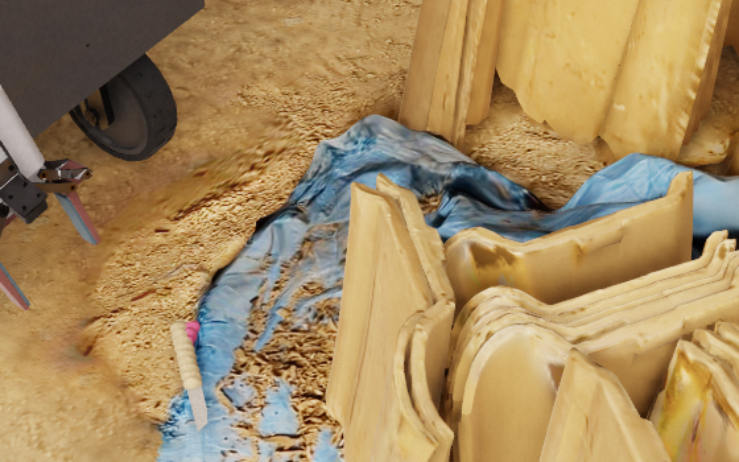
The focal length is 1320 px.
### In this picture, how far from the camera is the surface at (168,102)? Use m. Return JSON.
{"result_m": 1.59}

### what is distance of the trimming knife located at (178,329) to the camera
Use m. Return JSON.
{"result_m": 1.42}

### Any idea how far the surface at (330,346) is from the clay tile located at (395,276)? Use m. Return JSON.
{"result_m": 0.37}

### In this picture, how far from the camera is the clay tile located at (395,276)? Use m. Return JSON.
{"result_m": 1.06}

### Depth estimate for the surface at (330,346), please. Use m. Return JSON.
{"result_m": 1.41}

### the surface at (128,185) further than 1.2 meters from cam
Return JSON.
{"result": true}

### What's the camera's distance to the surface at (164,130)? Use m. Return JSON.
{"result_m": 1.60}

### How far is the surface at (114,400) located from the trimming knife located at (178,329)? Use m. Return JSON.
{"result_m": 0.11}

